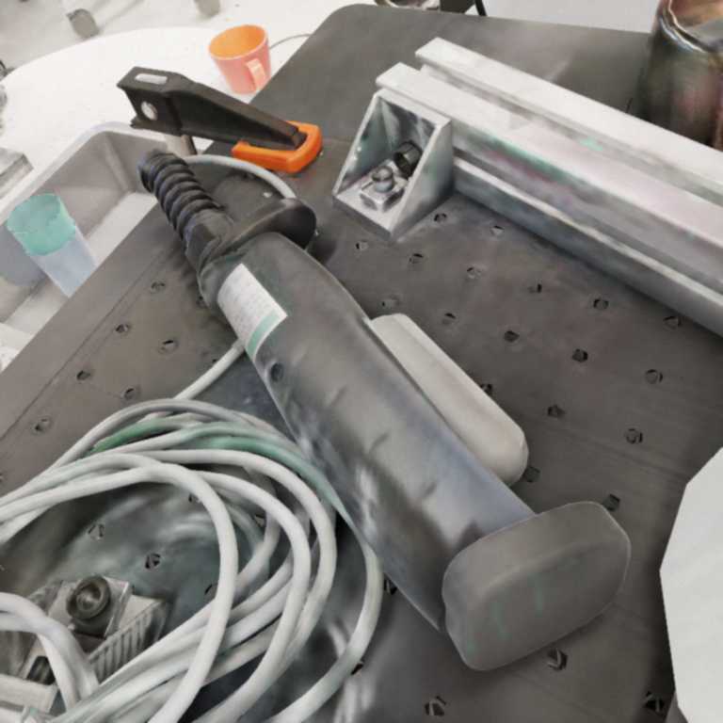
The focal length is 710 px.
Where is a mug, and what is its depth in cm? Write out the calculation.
Pixel: (253, 71)
Edges: (235, 26), (243, 94)
Span in pixels = sqrt((243 - 235)^2 + (94 - 26)^2) = 68 px
Actual span: about 6.5 cm
Distance = focal length * actual span / span in pixels = 710 * 6.5 / 68 = 67.9 cm
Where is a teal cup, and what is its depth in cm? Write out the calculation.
Pixel: (46, 211)
Edges: (16, 238), (66, 211)
Span in pixels = sqrt((66 - 16)^2 + (238 - 211)^2) = 57 px
Actual span: about 4.5 cm
Distance = focal length * actual span / span in pixels = 710 * 4.5 / 57 = 56.1 cm
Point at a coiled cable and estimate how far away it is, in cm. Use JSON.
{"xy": [188, 659], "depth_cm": 16.7}
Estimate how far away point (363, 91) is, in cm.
39.0
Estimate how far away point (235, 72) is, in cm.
65.3
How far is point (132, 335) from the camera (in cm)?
29.3
